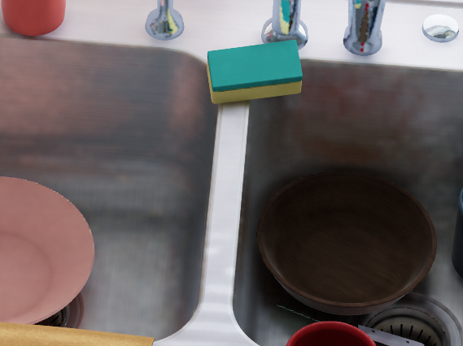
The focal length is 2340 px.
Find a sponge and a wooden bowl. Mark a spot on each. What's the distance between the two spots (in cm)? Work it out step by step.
Sponge: pixel (257, 68), depth ≈ 230.4 cm
Wooden bowl: pixel (360, 215), depth ≈ 245.4 cm
Difference in the image plane ≈ 18.4 cm
Depth difference = 245.4 - 230.4 = 15.0 cm
Distance = √(difference in the image plane² + depth difference²) = √(18.4² + 15.0²) = 23.7 cm
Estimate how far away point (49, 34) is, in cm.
235.3
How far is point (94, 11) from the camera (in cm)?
238.0
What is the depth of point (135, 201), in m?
2.459
